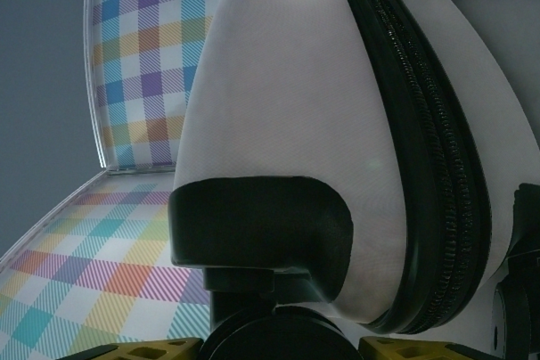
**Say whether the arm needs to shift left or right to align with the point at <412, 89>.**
right

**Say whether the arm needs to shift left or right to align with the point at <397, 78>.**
right

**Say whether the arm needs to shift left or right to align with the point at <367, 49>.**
right

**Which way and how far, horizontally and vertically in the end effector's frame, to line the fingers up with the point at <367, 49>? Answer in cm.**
right: 3.7 centimetres / up: 12.4 centimetres

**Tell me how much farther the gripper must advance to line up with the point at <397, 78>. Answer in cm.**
0.9 centimetres

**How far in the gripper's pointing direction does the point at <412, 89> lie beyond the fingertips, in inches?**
0.3 inches

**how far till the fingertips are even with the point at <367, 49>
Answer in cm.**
2.1 centimetres

